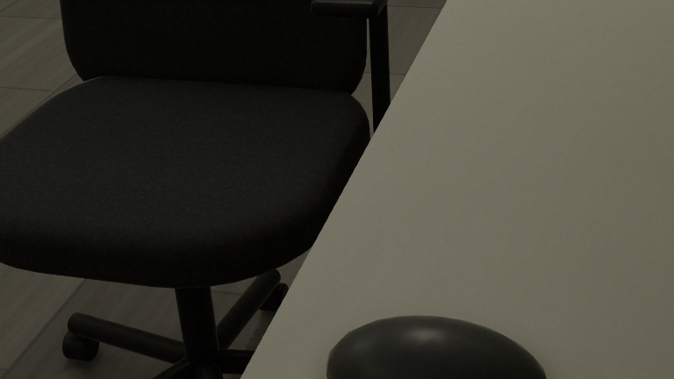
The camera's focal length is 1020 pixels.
**Order point 362,365 and point 274,253 by distance to the camera: which is closest?**
point 362,365

**Now find how far point 96,250 is from point 90,24. Measure in mm. Just the number.**
482

**closest to cam between point 90,24 and point 239,250?**
point 239,250

